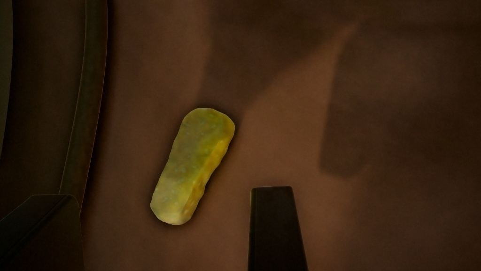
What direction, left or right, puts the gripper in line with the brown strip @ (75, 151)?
left

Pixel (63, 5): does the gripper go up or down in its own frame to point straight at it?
up

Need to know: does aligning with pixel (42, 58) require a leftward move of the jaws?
yes

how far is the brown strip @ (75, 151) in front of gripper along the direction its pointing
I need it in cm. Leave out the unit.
4.0

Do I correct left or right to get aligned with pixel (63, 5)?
left

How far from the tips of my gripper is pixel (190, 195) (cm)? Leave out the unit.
2.8

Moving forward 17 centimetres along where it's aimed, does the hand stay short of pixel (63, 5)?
no

